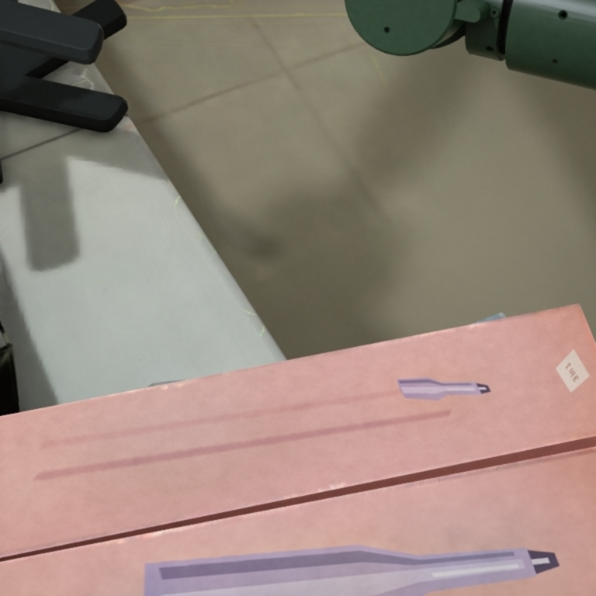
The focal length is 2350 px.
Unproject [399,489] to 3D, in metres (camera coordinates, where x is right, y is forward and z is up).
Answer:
(0.048, 1.109, -0.090)

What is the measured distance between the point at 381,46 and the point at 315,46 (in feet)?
4.127

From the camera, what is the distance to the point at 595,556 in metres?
1.083

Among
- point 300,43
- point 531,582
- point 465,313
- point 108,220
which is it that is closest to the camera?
point 531,582

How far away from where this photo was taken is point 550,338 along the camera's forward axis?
116.5 centimetres

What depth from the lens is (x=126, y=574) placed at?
108.3 cm

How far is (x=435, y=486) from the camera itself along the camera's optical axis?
1.109 meters

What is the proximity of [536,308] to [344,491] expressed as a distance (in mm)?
1552

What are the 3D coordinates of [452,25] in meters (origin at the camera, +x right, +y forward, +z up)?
(0.110, 1.671, 0.194)

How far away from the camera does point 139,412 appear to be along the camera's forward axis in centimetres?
114.4

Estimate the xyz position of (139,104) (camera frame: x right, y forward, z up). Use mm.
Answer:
(-195, 2881, 238)

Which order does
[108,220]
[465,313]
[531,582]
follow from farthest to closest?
[465,313]
[108,220]
[531,582]

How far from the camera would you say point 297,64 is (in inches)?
114.75

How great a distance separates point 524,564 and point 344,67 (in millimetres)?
1872

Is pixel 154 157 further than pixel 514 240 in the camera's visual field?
No

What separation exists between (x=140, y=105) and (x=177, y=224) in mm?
1087

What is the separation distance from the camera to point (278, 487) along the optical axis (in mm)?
1113

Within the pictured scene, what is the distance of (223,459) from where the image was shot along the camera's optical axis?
1125 millimetres

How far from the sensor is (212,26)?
9.728 ft

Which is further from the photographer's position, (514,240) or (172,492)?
(514,240)

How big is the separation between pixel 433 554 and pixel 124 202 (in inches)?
31.26

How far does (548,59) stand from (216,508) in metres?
0.669

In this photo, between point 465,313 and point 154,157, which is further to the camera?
point 465,313
